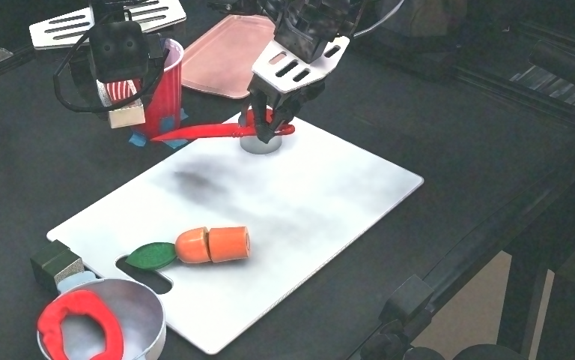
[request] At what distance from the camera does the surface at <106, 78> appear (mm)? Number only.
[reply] 773
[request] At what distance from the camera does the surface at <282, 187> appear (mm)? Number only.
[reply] 1042
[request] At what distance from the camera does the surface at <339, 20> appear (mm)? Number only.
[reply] 825
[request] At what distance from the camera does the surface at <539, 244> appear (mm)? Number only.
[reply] 1435
